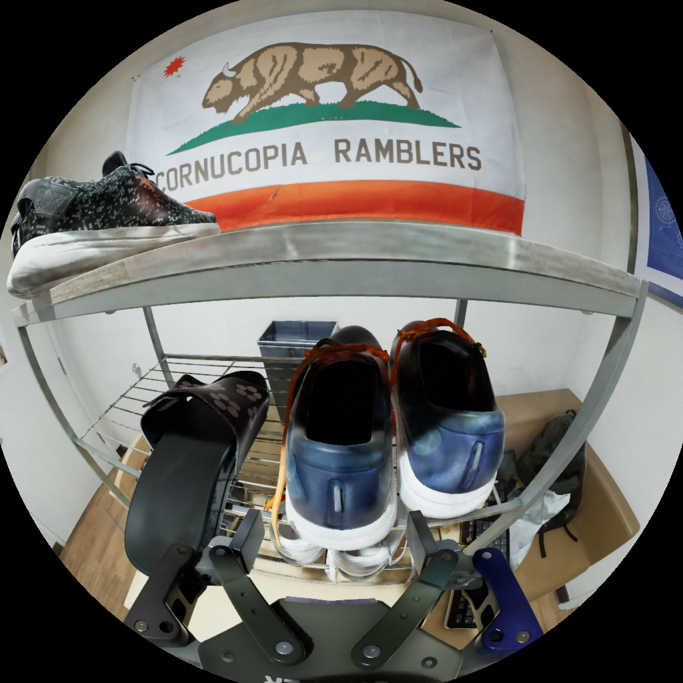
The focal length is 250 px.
Q: Measure pixel column 137, row 409 to pixel column 348, row 384, straight line. Answer in centimeters. No need to be exact.
A: approx. 152 centimeters
Q: Under 30 centimeters from the camera, the black slide sandal near column 180, row 501? Answer yes or no.
A: yes
Q: How far into the scene is pixel column 521, row 131, counting from the camera (centimeters)? No need to be exact.
A: approx. 45 centimeters
Q: Depth estimate for the metal shoe rack near column 199, row 270, please. Answer in centimeters. No need to be exact.
A: approx. 8 centimeters
